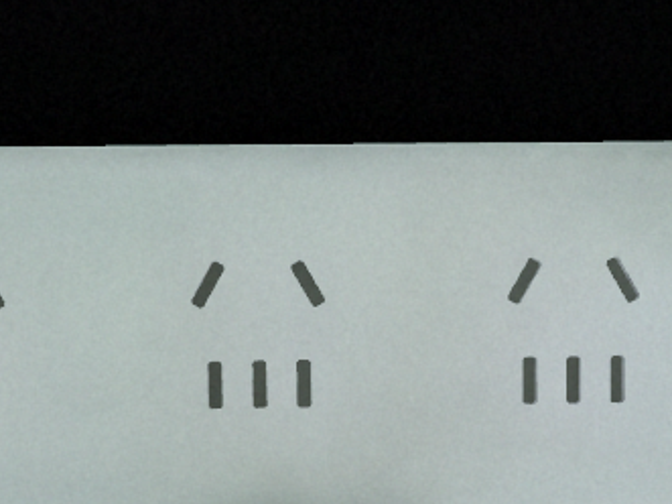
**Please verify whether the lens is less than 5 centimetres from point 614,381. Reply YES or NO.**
NO

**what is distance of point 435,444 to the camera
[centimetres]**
Somewhere near 10.2 centimetres.

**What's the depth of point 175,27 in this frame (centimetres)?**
Depth: 13.0 centimetres.

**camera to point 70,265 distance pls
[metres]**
Maybe 0.103 metres.

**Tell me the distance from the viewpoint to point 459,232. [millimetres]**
Estimated at 106 millimetres.

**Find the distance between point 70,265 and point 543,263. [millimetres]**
They're about 67 millimetres apart.

